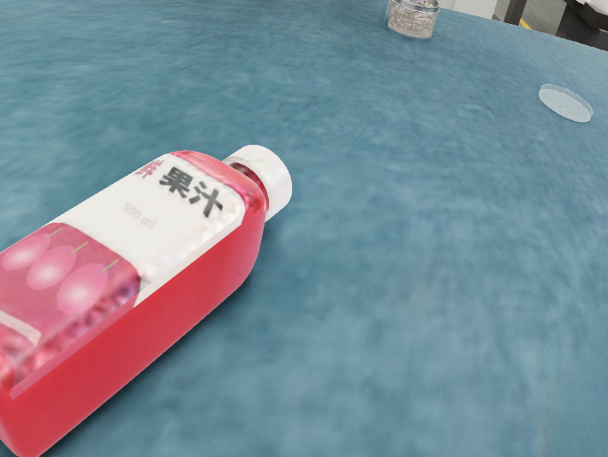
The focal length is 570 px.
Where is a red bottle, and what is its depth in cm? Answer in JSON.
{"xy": [19, 324], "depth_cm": 18.5}
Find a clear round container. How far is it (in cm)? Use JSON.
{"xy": [408, 25], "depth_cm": 57.1}
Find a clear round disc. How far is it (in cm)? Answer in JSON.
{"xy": [557, 98], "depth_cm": 52.1}
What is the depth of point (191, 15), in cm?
55.5
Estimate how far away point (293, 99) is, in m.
0.444
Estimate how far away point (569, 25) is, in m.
0.882
